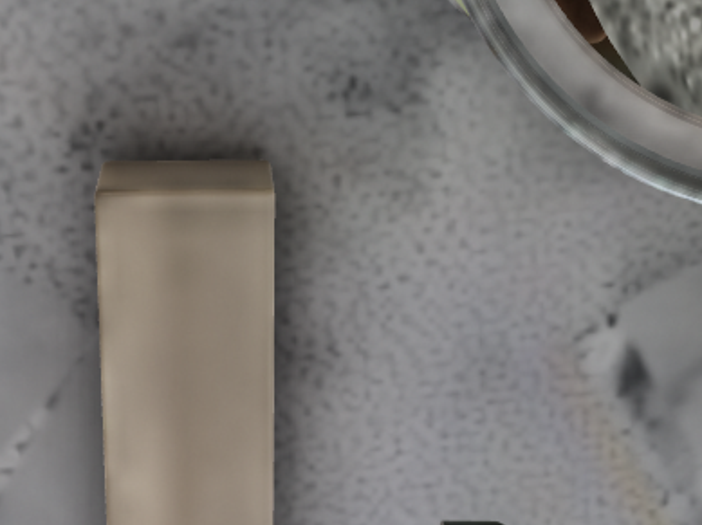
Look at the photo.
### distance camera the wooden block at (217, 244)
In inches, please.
7.6

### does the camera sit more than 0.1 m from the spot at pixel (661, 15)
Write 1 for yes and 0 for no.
1

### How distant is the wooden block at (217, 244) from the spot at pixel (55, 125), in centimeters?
3.1

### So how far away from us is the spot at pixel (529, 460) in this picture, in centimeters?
22.9

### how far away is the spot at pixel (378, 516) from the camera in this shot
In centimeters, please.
23.0

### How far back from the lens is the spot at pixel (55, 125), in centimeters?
20.1

